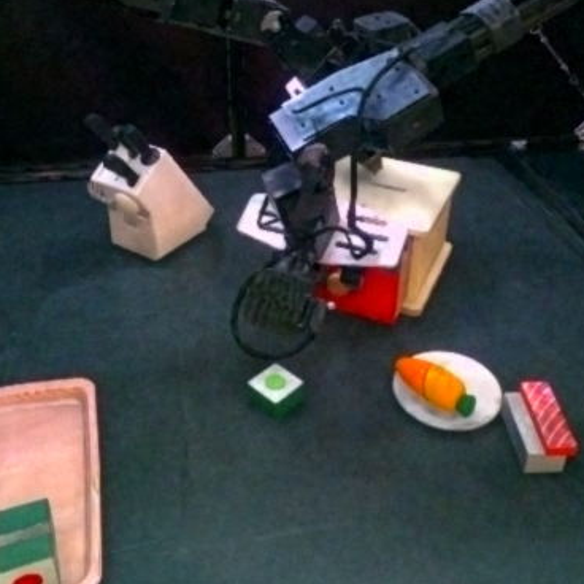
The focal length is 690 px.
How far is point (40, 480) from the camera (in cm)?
54.8
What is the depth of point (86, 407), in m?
0.603
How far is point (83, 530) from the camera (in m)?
0.511
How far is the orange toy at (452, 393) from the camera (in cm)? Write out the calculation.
Real size ≈ 4.8 cm
Endpoints: (425, 380), (475, 405)
Apparent size = √((475 - 425)² + (405 - 380)²) = 56 px
Distance = focal length · real size / apparent size = 690 · 4.8 / 56 = 59.1 cm
